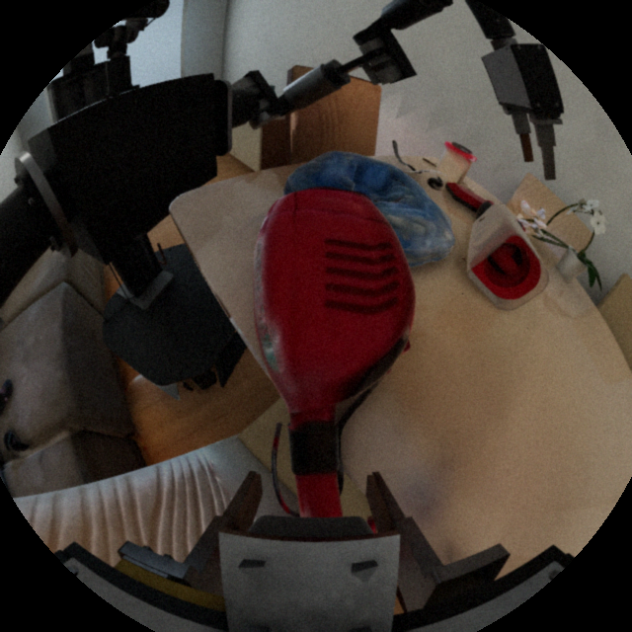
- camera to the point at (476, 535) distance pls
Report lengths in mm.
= 134
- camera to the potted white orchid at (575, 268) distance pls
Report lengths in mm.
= 407
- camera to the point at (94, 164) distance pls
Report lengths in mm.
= 189
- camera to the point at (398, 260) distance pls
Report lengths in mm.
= 160
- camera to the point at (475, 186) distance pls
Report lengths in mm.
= 642
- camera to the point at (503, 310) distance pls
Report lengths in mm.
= 306
